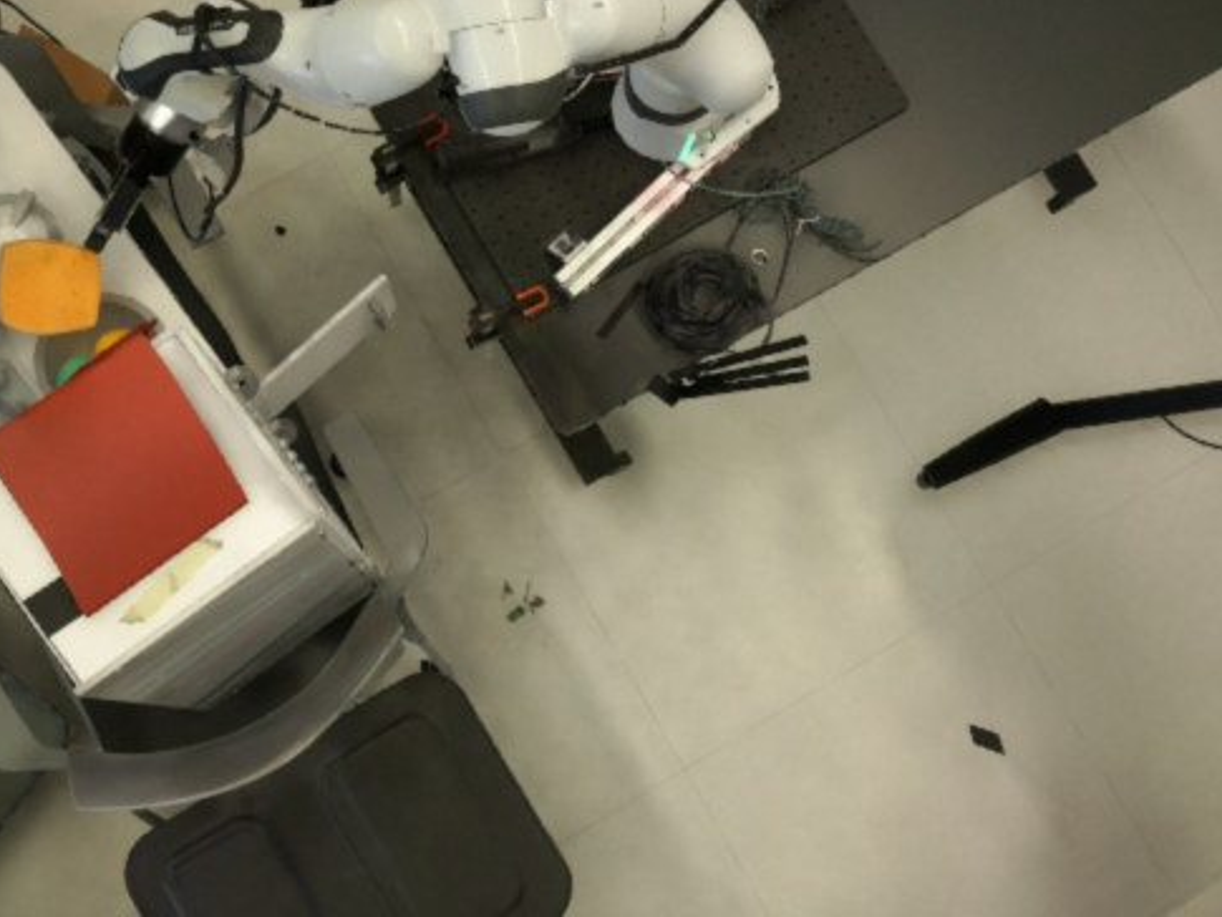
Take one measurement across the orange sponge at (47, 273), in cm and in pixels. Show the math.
Real size: about 11.3 cm
Endpoints: (47, 239), (47, 335)
Apparent size = 335 - 239 = 96 px
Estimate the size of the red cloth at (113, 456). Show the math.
Real size: about 21.3 cm
Endpoints: (65, 381), (176, 555)
Apparent size = sqrt((176 - 65)^2 + (555 - 381)^2) = 206 px
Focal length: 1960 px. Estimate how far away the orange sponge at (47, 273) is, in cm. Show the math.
Distance = focal length * real size / apparent size = 1960 * 11.3 / 96 = 230.7 cm
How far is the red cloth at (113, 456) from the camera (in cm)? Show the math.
Distance = focal length * real size / apparent size = 1960 * 21.3 / 206 = 202.7 cm
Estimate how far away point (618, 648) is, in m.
3.26
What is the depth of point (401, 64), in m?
1.97
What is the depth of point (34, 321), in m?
2.33
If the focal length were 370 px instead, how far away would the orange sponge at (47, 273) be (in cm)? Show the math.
Distance = focal length * real size / apparent size = 370 * 11.3 / 96 = 43.6 cm
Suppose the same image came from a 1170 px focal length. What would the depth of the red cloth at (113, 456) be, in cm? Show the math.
Distance = focal length * real size / apparent size = 1170 * 21.3 / 206 = 121.0 cm
